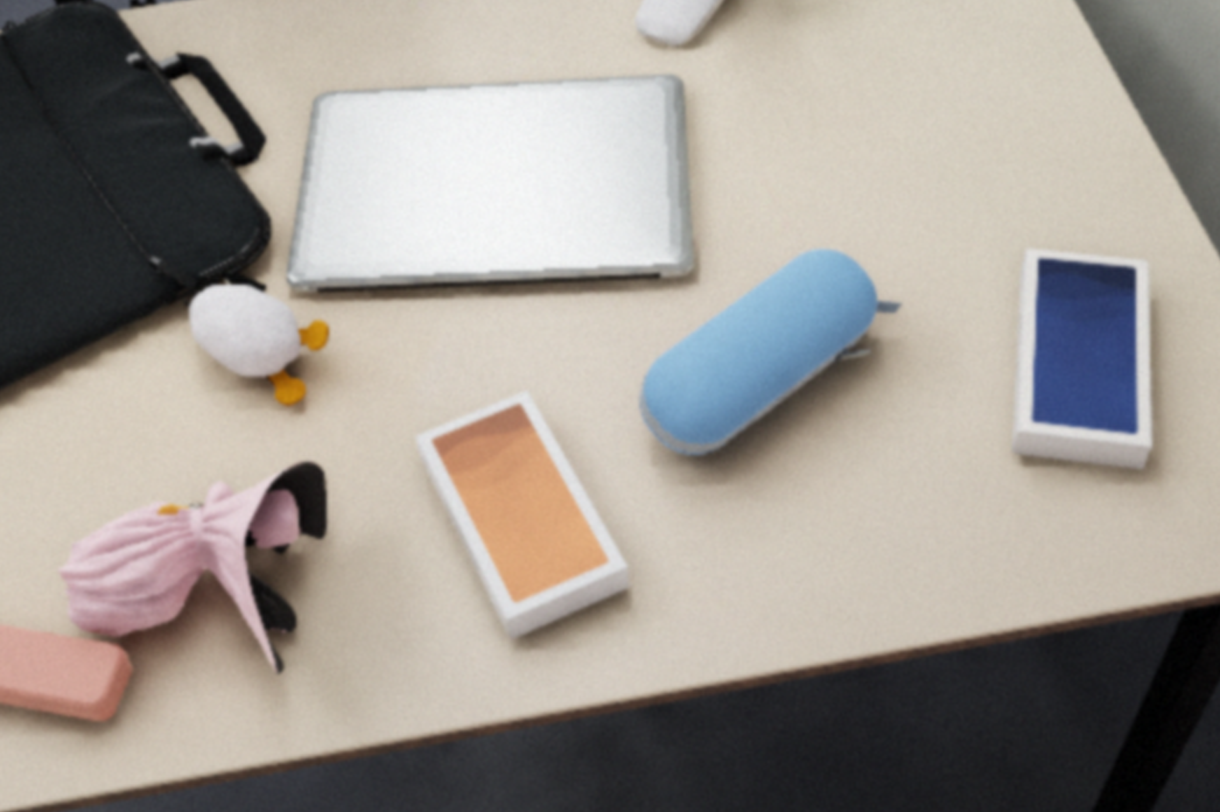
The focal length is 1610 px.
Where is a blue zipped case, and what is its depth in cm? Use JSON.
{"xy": [705, 390], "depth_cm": 111.5}
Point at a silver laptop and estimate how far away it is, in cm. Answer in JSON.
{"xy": [446, 194], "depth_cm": 131.8}
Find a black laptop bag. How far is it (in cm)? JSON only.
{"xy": [89, 152], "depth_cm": 136.7}
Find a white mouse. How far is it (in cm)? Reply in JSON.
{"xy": [677, 12], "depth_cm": 143.0}
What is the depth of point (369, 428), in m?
1.201
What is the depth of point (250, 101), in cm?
143.7
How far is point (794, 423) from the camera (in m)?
1.172
